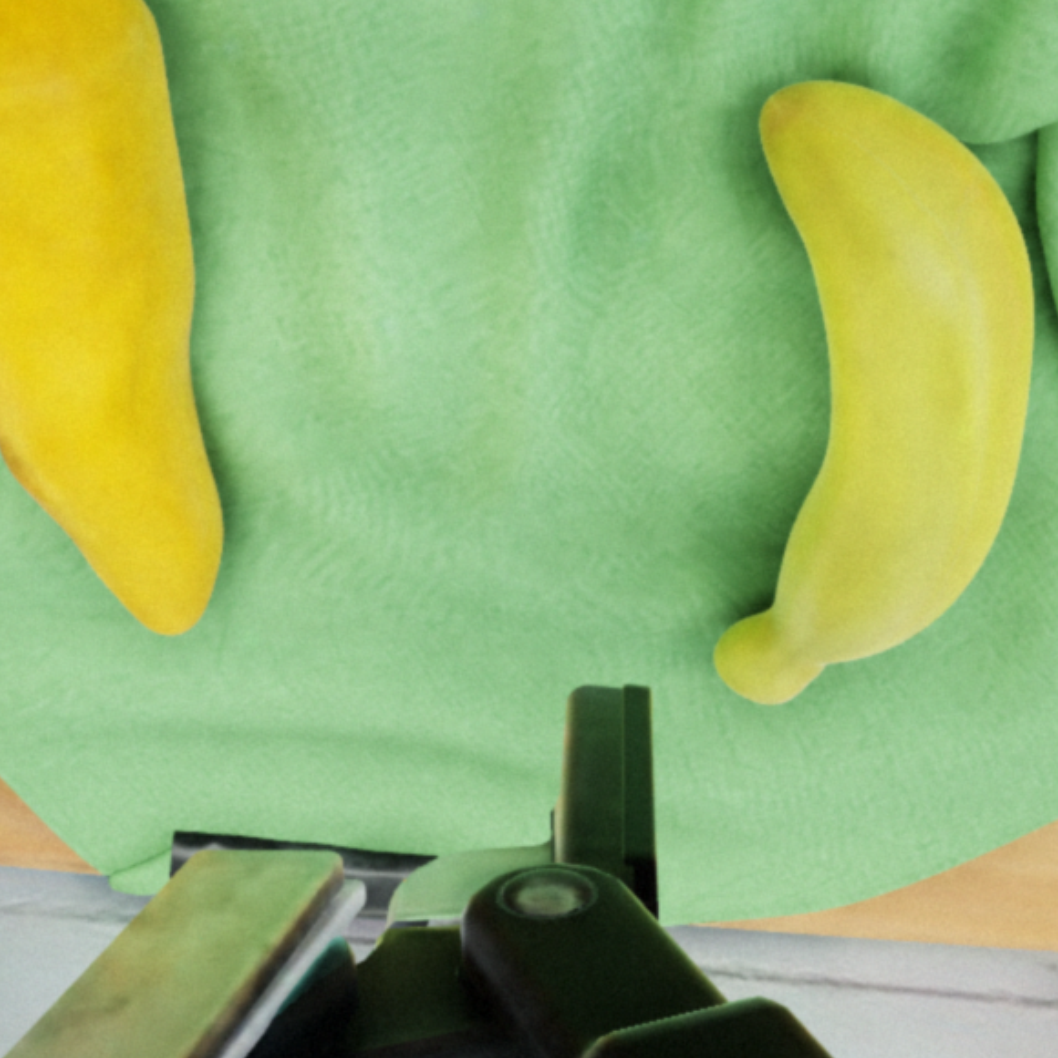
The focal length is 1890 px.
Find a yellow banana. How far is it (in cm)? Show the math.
Location: (856, 557)
Edge pixels: (860, 658), (907, 106)
Span in pixels = √((907 - 860)² + (658 - 106)²) = 554 px
True span ≈ 8.0 cm
Distance = focal length × true span / span in pixels = 1890 × 8.0 / 554 = 27.3 cm
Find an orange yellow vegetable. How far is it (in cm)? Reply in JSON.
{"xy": [57, 165], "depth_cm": 23.7}
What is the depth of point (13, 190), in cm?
23.9
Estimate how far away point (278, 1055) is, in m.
0.110
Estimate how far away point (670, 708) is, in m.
0.328
